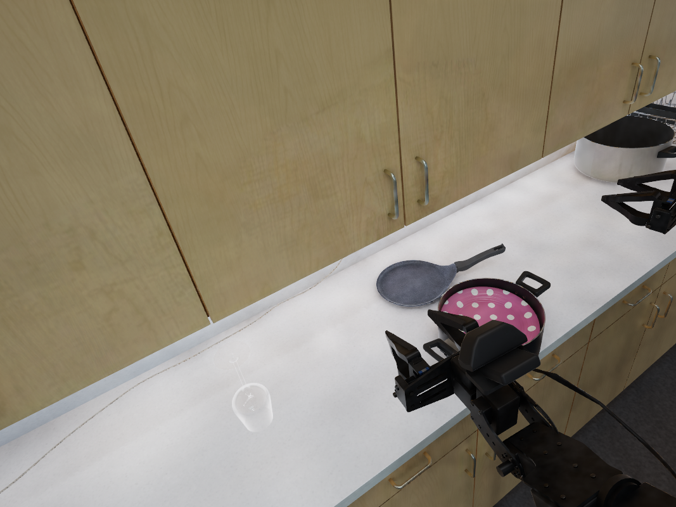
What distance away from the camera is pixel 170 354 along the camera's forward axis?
48.11 inches

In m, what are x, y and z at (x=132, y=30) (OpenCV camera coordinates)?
(-0.254, -0.276, 0.565)

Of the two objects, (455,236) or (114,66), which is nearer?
(114,66)

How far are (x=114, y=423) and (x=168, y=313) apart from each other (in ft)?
1.647

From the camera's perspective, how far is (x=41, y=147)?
571 millimetres

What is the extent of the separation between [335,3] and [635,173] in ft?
4.459

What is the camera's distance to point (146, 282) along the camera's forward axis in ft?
2.375

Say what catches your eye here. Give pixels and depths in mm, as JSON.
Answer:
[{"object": "cabinet door", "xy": [491, 128], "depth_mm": 999}, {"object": "blue-grey flat pan", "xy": [416, 284], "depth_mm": 1319}, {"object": "pot", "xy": [536, 307], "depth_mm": 1070}]

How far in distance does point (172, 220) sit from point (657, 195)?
29.83 inches

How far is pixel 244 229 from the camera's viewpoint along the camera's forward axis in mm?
775

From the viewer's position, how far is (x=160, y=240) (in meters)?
0.706

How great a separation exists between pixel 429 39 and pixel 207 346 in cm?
93.6

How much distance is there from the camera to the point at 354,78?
2.495 ft

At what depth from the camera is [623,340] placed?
1.474 meters

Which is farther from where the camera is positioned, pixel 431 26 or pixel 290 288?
pixel 290 288

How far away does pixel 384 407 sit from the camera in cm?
101.0

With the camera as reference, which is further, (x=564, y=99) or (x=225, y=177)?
(x=564, y=99)

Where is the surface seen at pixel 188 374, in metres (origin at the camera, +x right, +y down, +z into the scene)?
(-0.386, 0.312, 1.176)
